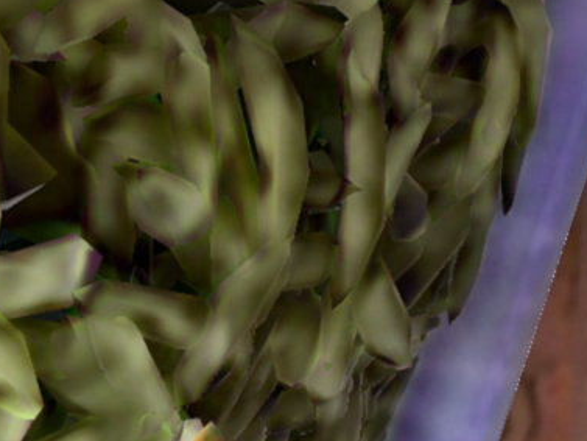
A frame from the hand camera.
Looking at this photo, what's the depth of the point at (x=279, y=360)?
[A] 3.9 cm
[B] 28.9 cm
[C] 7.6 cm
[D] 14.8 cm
B
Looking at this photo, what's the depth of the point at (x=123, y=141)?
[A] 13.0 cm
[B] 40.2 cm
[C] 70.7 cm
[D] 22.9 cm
D
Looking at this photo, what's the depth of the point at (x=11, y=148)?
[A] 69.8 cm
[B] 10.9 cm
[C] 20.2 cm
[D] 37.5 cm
C
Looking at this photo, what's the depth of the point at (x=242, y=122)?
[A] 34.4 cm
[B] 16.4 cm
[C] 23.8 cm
C
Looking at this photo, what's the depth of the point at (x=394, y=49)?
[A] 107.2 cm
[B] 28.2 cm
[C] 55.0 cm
B
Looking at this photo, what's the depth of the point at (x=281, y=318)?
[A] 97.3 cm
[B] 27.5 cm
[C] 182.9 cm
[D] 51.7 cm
B
